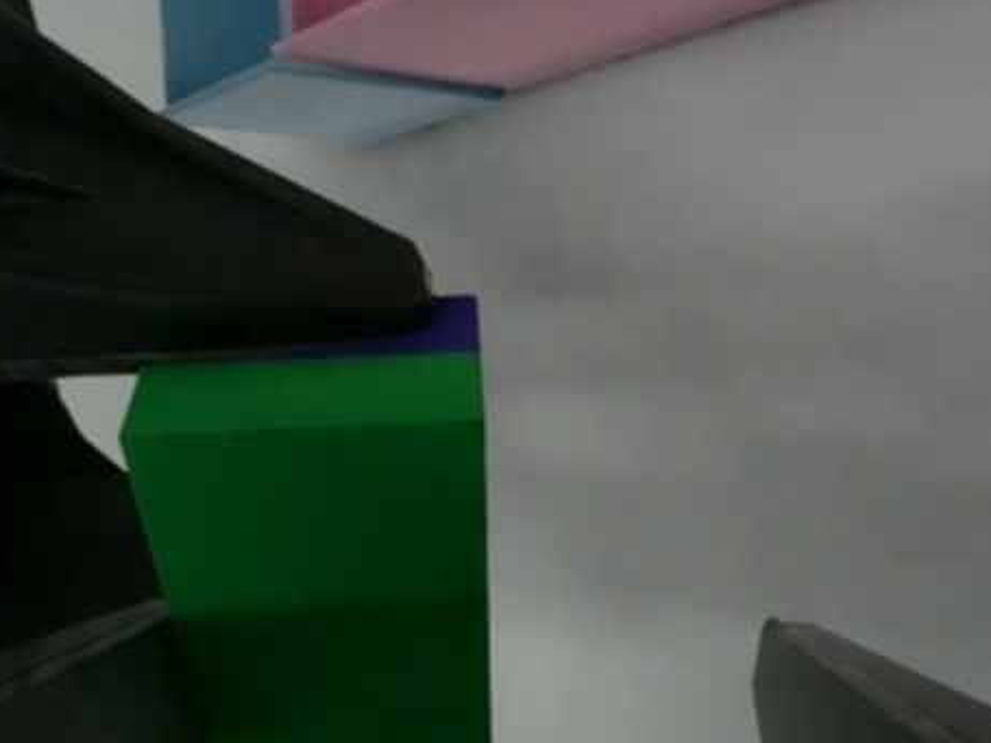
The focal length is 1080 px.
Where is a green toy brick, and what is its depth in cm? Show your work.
Location: (308, 591)
Opposite edges: (163, 594), (487, 580)
Apparent size = √((487 − 163)² + (594 − 580)²) = 324 px
True size ≈ 3.2 cm
Depth = focal length × true size ÷ apparent size = 1080 × 3.2 ÷ 324 = 10.7 cm
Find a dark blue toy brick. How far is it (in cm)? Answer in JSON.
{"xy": [458, 338], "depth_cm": 10.4}
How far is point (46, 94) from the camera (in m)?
0.128
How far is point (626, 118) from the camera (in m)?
0.286
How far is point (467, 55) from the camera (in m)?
0.278
